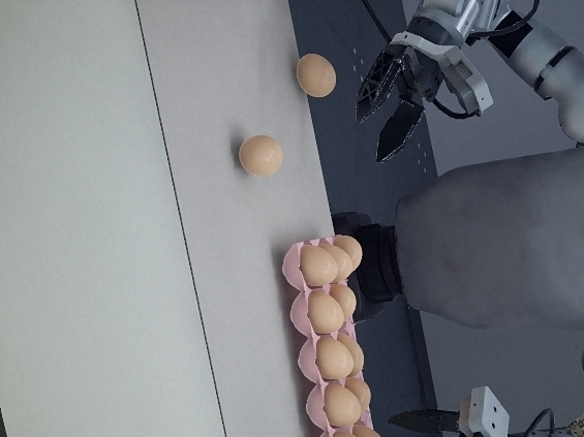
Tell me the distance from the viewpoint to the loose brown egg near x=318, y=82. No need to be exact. 2.0 m
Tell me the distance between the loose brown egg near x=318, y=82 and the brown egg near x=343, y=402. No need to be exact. 0.3 m
